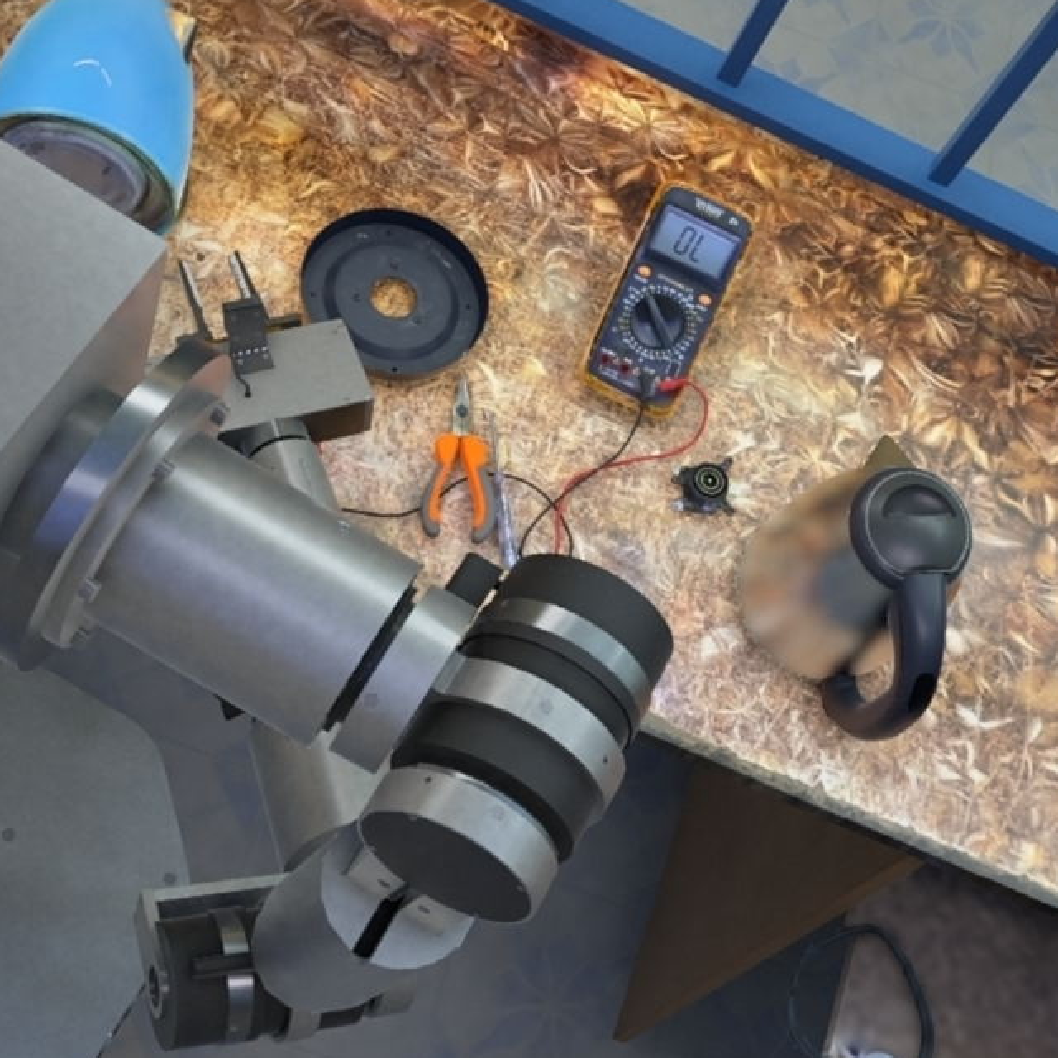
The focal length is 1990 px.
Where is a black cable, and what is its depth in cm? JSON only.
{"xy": [814, 1055], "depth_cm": 180.3}
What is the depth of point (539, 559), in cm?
97.6
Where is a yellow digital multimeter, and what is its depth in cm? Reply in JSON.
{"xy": [647, 298], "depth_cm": 163.4}
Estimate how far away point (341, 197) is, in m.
1.656
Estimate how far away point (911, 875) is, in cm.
191.9
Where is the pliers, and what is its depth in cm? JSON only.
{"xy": [471, 453], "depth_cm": 158.3}
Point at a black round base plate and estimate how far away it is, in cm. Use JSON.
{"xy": [381, 344], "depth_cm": 160.3}
